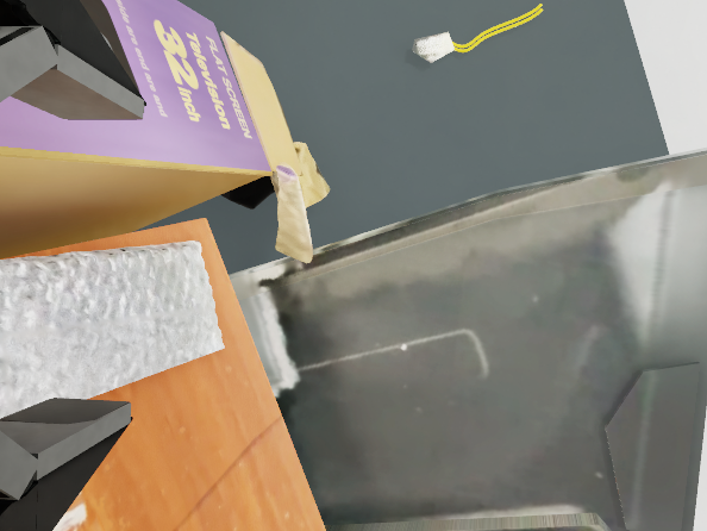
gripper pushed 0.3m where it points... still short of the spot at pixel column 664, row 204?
no
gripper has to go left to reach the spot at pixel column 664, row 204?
no
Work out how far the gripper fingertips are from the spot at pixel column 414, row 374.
0.279m
